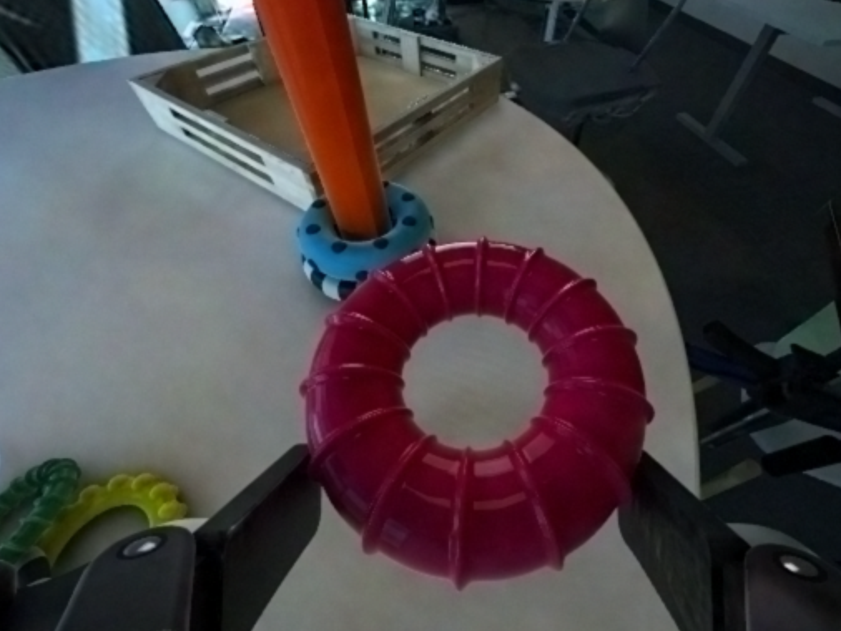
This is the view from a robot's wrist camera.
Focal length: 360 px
1. Find the true width of the pink ring @ (359,417). Use a full sentence.
The pink ring @ (359,417) is approximately 8.2cm in width.
2. What's the spatial distance between the green ring @ (60,484) and the ring holder @ (318,14)? Use a full sentence.
The real-world distance between the green ring @ (60,484) and the ring holder @ (318,14) is approximately 24.8cm.
3. I'd like the distance from the camera to the green ring @ (60,484). Use a full sentence.
The green ring @ (60,484) lies at roughly 17.0cm from the camera.
